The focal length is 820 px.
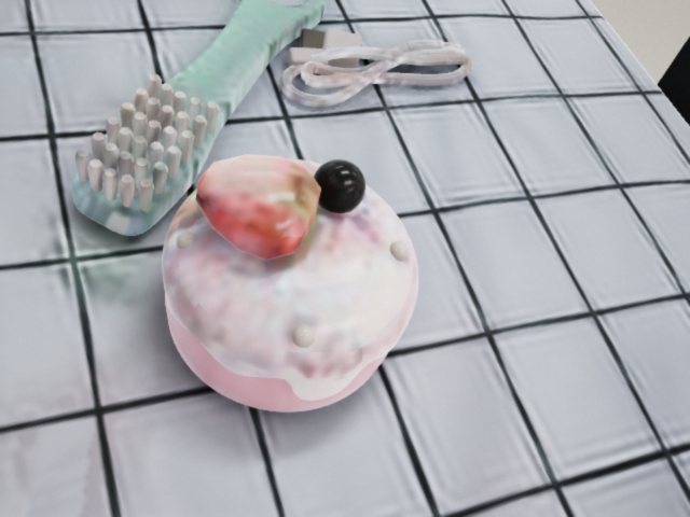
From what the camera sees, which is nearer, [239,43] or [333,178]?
[333,178]

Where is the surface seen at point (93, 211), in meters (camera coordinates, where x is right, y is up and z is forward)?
(-0.072, 0.013, 0.235)

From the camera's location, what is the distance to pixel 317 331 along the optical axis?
19.3 cm

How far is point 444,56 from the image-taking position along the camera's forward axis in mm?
306

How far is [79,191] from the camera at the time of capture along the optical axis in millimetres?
234

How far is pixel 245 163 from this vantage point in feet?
0.648

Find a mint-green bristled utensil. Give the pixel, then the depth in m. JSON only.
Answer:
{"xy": [132, 190], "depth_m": 0.228}

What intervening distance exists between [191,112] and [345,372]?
0.100m

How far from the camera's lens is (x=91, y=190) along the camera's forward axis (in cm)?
23.4

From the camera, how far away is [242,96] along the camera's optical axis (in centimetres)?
27.7

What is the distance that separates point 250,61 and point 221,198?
103mm

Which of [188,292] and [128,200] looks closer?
[188,292]

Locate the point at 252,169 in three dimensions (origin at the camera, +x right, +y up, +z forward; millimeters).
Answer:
(-22, 21, 196)

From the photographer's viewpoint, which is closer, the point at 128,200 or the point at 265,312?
the point at 265,312

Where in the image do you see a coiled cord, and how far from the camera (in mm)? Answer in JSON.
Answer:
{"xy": [330, 61], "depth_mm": 299}

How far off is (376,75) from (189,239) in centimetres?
12.2

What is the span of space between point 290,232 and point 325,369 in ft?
0.112

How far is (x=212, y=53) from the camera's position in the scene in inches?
10.95

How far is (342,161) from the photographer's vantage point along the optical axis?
0.686 ft

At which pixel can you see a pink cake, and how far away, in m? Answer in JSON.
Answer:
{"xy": [290, 253], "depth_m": 0.196}
